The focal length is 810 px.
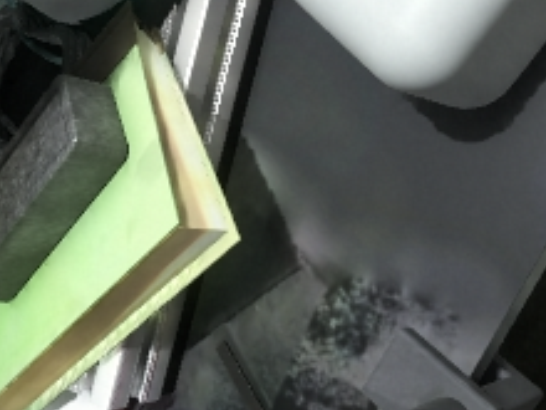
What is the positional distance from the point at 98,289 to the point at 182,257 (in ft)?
0.14

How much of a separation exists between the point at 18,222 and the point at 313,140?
0.15 meters

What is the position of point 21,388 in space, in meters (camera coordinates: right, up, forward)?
(-0.133, -0.098, 0.468)

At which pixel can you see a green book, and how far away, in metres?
(26, 349), 0.446 metres

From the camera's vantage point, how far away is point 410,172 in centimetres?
40.6

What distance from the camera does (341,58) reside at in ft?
1.43

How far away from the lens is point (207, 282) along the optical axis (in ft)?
1.60

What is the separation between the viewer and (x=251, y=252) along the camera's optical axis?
468mm

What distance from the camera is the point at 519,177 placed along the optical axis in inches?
14.54

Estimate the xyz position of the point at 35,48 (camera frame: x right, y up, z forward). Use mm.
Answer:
(-156, 105, 570)

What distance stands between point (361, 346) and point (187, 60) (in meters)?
0.17

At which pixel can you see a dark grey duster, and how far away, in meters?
(8, 202), 0.428 meters

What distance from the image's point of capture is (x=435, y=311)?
0.39m

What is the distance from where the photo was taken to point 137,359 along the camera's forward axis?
465mm

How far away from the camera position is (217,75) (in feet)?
1.50
